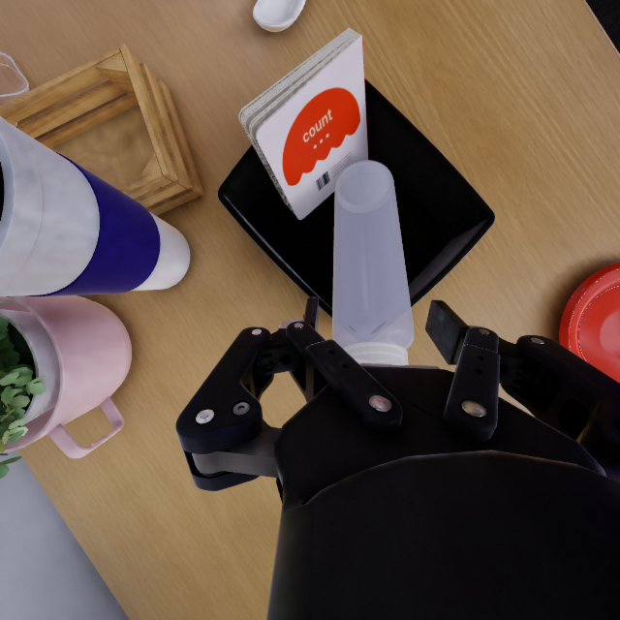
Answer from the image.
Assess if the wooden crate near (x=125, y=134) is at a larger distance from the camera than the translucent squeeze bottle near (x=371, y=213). yes
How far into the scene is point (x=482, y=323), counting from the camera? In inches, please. Around 9.8 inches.
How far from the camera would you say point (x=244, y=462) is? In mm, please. Around 73 millimeters.
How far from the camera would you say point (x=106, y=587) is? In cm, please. Its depth is about 31.7 centimeters.
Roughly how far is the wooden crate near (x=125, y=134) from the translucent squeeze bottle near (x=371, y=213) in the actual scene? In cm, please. That's roughly 26.6 centimeters.
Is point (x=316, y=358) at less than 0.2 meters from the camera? yes
